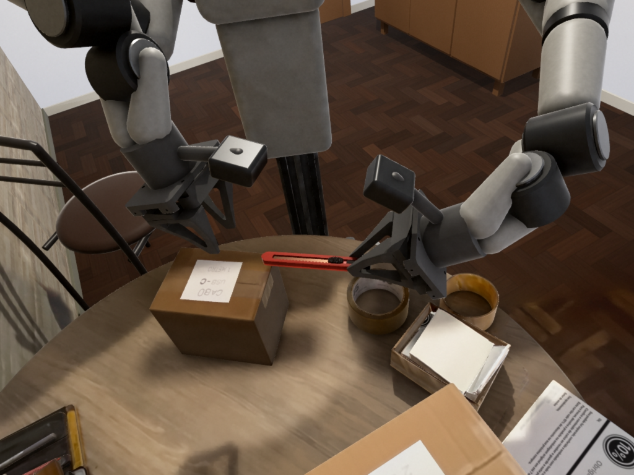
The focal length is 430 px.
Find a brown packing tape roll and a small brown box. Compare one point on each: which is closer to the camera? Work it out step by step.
Brown packing tape roll: pixel (397, 320), depth ≈ 62.7 cm
Small brown box: pixel (207, 318), depth ≈ 55.1 cm
Depths: 55.1 < 62.7
Closer to the camera: small brown box
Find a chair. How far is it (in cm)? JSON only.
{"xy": [99, 225], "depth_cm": 134.1}
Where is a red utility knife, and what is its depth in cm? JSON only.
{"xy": [337, 265], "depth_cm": 48.8}
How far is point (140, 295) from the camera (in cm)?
74.6
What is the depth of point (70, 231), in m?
1.339
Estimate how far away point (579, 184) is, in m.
1.869
